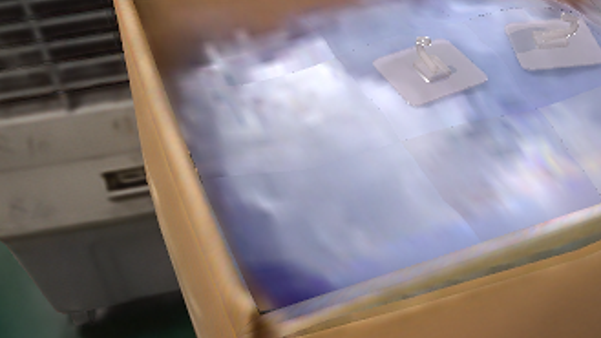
<question>How much more depth does point [534, 77] have than point [393, 234]?
A. 319 mm
B. 553 mm
C. 184 mm
D. 106 mm</question>
<answer>D.</answer>
<question>Which lies at a shorter distance from the camera: point [216, 75] or point [61, 207]?
A. point [61, 207]
B. point [216, 75]</question>
<answer>B.</answer>
<question>Distance from point [534, 77] to point [216, 75]?
A. 121 mm
B. 218 mm
C. 712 mm
D. 395 mm</question>
<answer>B.</answer>
<question>How much farther from the viewer is point [57, 238] than point [170, 75]?
A. 684 mm
B. 390 mm</question>
<answer>A.</answer>
<question>Work out how far point [41, 287] is from the camera's viewpoint.
A. 1297 mm
B. 854 mm</question>
<answer>A.</answer>
<question>What is the Euclidean distance between point [57, 238] and point [170, 75]?
A. 212 mm
B. 111 mm
C. 769 mm
D. 404 mm</question>
<answer>C.</answer>
